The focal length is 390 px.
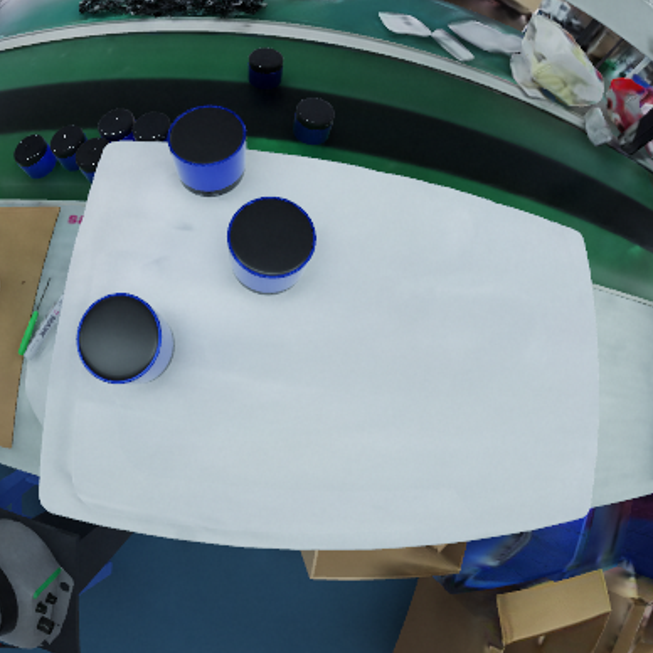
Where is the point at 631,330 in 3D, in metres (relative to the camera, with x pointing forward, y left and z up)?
(0.631, -0.636, -0.011)

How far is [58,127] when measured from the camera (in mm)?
489

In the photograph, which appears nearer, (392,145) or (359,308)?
(359,308)

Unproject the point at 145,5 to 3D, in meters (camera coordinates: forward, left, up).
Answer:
(0.540, 0.337, 0.671)

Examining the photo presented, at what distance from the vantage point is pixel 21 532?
340 mm

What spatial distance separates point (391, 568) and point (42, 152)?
1159mm

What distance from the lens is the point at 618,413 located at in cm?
59.1

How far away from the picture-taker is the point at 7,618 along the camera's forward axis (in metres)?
0.232

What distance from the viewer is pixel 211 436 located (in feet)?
0.885

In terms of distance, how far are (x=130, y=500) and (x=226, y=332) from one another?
153 mm

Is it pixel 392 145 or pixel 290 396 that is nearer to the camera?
pixel 290 396

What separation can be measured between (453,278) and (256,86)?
488 mm

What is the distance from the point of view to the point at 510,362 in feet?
1.087

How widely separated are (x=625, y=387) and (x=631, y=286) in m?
0.225

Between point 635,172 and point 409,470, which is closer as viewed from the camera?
point 409,470

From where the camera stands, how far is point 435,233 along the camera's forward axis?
13.18 inches

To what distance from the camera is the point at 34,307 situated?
0.427 metres
